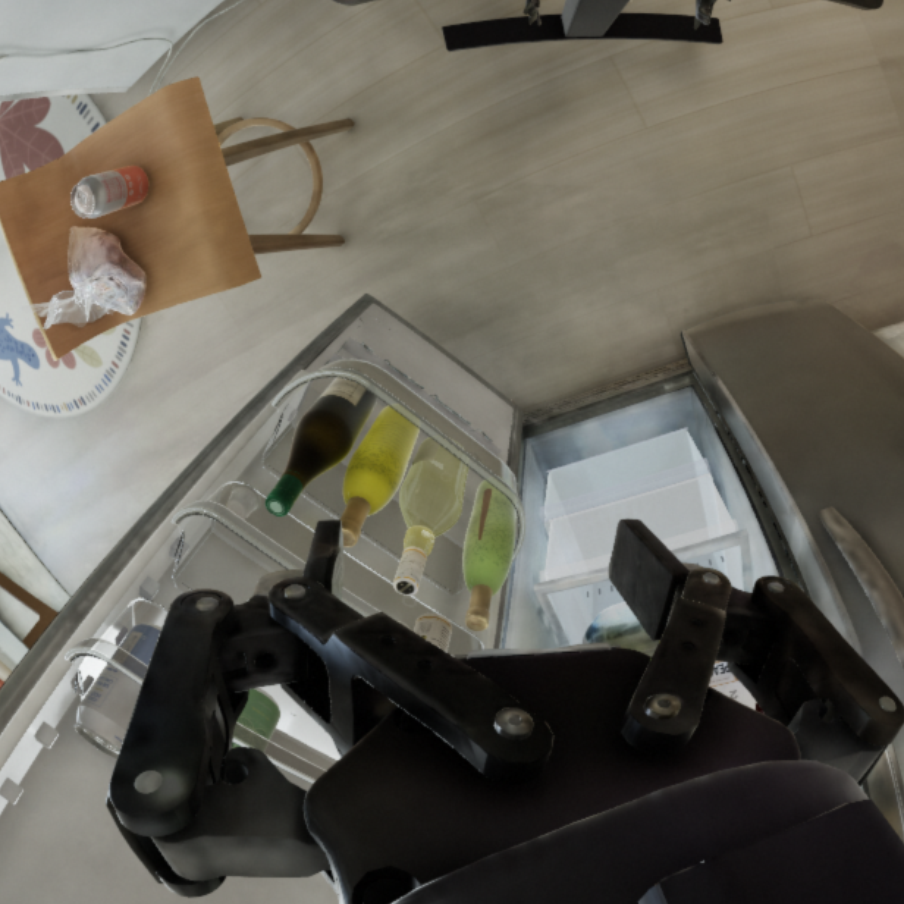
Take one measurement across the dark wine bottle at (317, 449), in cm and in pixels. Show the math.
Actual span ≈ 6.3 cm
Edge pixels: (293, 434), (337, 463)
Span in pixels = √((337 − 293)² + (463 − 434)²) = 53 px
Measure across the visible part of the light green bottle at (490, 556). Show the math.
Actual span ≈ 6.3 cm
Edge pixels: (463, 552), (511, 560)
Span in pixels = √((511 − 463)² + (560 − 552)²) = 49 px
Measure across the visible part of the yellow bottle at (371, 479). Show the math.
Actual span ≈ 6.7 cm
Edge pixels: (348, 464), (394, 494)
Span in pixels = √((394 − 348)² + (494 − 464)²) = 55 px
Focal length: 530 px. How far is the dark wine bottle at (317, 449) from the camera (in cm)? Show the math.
Depth = focal length × actual span / span in pixels = 530 × 6.3 / 53 = 63.0 cm
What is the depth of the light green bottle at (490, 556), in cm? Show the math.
Depth = focal length × actual span / span in pixels = 530 × 6.3 / 49 = 68.1 cm
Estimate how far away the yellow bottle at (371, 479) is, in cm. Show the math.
Depth = focal length × actual span / span in pixels = 530 × 6.7 / 55 = 64.6 cm
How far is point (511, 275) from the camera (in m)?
1.202
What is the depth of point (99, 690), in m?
0.368
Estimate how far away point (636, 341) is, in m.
1.206
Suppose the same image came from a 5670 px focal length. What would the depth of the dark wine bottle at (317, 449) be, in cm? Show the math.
Depth = focal length × actual span / span in pixels = 5670 × 6.3 / 53 = 674.0 cm
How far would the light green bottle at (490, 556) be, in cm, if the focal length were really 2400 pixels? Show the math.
Depth = focal length × actual span / span in pixels = 2400 × 6.3 / 49 = 308.6 cm
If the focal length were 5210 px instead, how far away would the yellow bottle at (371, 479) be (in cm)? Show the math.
Depth = focal length × actual span / span in pixels = 5210 × 6.7 / 55 = 634.7 cm
